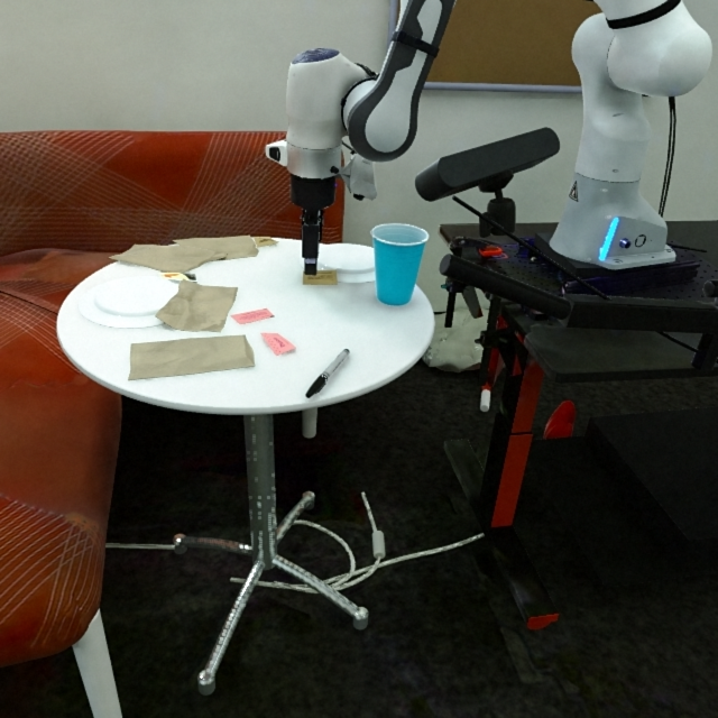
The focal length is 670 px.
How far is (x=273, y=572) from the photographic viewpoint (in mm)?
1523

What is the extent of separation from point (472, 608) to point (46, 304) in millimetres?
1196

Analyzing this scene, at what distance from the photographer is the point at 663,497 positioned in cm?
151.9

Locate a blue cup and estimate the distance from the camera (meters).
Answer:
[399,250], 1.066 meters

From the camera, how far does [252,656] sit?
133.8 cm

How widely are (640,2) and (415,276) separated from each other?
509 millimetres

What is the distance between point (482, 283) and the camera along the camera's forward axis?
59.8 centimetres

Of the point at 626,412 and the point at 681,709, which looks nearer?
the point at 681,709

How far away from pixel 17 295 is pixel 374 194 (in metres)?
1.001

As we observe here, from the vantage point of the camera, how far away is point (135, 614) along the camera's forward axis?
1.406 meters

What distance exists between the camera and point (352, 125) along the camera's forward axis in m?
0.946

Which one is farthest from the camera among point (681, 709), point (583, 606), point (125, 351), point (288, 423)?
point (288, 423)

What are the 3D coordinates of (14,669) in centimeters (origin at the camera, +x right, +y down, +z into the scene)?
(-66.5, 59.8, 128.5)

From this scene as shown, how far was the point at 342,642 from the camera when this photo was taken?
1.379 m

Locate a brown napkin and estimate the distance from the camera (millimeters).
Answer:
[208, 314], 1058 millimeters

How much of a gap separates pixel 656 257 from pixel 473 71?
3.708 feet

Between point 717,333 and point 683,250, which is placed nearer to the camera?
point 717,333

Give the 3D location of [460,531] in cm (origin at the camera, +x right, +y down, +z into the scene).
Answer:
(25.5, 43.2, 167.0)

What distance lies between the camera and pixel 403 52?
2.965ft

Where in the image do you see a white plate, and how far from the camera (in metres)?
(98, 306), 1.047 metres
